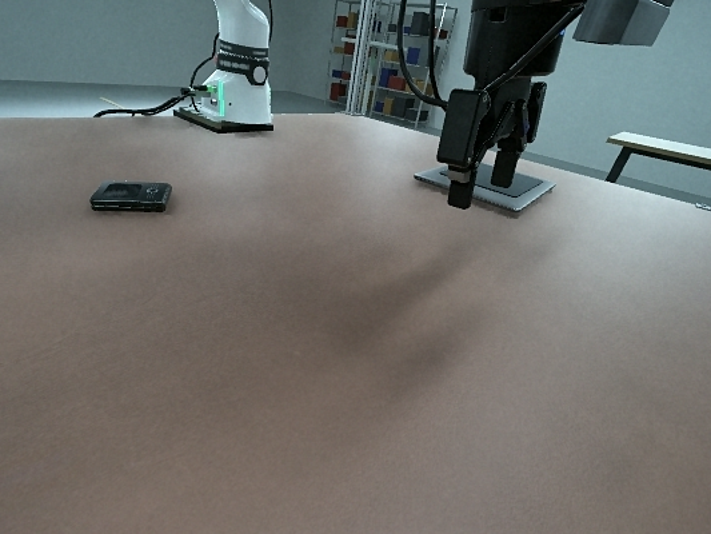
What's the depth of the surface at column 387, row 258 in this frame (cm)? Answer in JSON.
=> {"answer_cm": 44.1}
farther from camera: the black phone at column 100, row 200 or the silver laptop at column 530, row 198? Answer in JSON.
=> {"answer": "silver laptop"}
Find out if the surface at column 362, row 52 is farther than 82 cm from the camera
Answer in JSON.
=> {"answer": true}
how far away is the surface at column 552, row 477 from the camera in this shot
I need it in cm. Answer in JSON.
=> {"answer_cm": 23.0}
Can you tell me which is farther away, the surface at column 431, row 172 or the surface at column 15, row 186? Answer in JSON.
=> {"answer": "surface at column 431, row 172"}
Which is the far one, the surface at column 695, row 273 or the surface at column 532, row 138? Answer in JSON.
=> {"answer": "surface at column 695, row 273"}
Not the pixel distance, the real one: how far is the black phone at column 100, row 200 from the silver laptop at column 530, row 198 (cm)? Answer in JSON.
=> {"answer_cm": 70.8}
